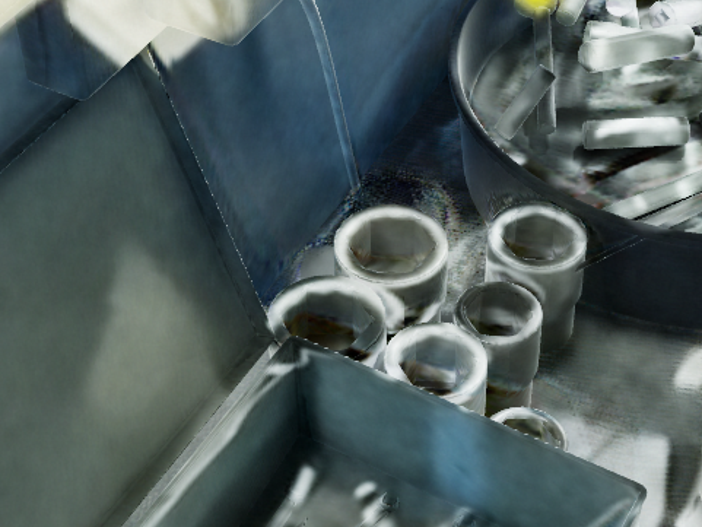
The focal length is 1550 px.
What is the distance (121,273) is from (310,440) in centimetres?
14.9

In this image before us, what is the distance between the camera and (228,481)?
2.222 ft

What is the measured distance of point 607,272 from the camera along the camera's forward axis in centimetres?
78.1

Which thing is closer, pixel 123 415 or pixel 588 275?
pixel 123 415

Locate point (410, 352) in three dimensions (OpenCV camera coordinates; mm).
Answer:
(27, 40, 712)

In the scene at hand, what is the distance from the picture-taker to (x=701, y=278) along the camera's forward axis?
761 mm

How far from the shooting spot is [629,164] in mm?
838

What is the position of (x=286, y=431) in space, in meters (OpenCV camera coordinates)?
(-0.030, 0.077, 0.716)

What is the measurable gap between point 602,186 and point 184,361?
0.905 ft

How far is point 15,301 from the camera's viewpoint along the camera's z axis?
58.0cm

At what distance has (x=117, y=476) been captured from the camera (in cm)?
63.3

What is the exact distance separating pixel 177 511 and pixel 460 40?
335 mm

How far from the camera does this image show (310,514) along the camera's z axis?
70.3 centimetres

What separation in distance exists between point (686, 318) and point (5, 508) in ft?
1.200

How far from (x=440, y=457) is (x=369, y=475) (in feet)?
0.145

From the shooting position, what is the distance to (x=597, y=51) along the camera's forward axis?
794mm

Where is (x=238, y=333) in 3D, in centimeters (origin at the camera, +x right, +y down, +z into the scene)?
(-5.0, 3.1, 68.7)

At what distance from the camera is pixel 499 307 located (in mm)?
739

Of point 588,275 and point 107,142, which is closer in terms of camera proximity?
point 107,142

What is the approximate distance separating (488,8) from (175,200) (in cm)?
31.2
